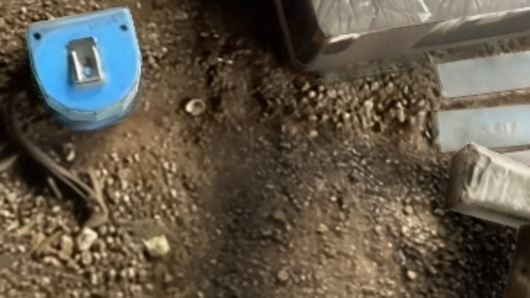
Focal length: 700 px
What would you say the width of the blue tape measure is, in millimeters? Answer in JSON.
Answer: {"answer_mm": 59}
